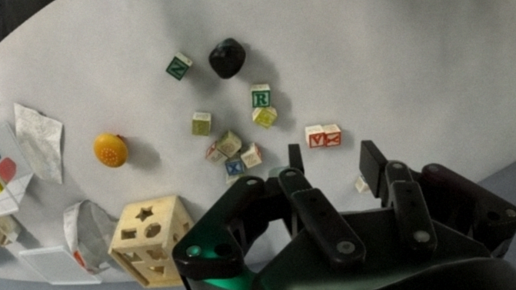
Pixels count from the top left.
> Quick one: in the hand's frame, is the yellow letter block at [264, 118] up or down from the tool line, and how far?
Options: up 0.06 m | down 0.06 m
down 0.06 m
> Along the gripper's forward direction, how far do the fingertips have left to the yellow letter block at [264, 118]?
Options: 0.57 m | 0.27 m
0.27 m
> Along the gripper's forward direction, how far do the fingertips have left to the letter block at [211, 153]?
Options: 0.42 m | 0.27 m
0.27 m
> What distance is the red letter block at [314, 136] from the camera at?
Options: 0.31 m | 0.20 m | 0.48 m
0.48 m
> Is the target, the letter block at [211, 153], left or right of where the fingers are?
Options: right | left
left
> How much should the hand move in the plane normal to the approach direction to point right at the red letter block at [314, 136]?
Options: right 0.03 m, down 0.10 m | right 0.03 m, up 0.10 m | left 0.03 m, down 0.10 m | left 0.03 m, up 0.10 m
right 0.03 m, down 0.10 m
